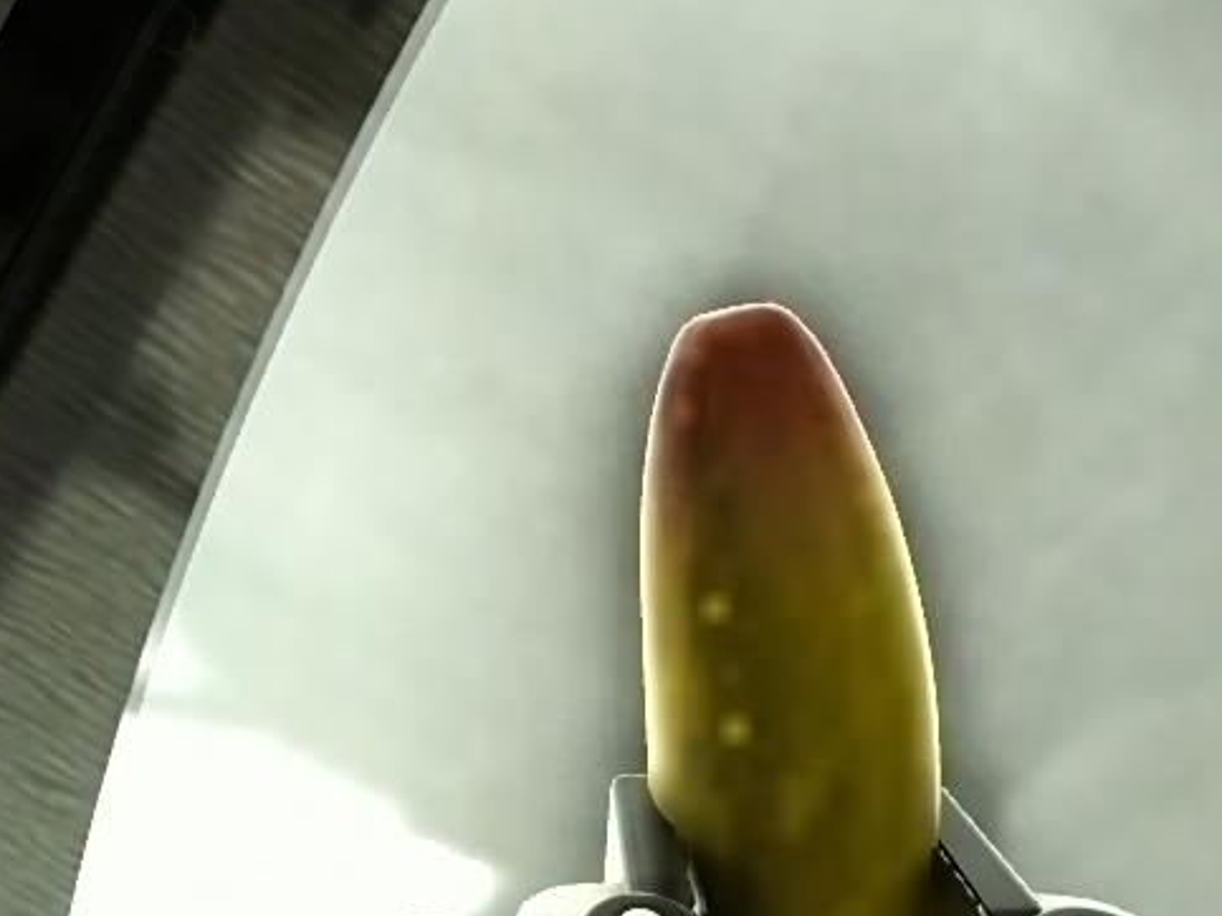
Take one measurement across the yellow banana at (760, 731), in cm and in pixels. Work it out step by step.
Real size ≈ 3.3 cm
Endpoints: (648, 736), (938, 725)
Apparent size = √((938 - 648)² + (736 - 725)²) = 290 px
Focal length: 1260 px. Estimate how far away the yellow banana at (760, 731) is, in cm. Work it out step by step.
Distance from the camera = focal length · real size / apparent size = 1260 · 3.3 / 290 = 14.3 cm
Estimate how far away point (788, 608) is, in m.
0.14
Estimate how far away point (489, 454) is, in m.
0.16
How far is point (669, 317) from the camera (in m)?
0.16
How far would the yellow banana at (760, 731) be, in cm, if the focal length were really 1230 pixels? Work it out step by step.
Distance from the camera = focal length · real size / apparent size = 1230 · 3.3 / 290 = 14.0 cm
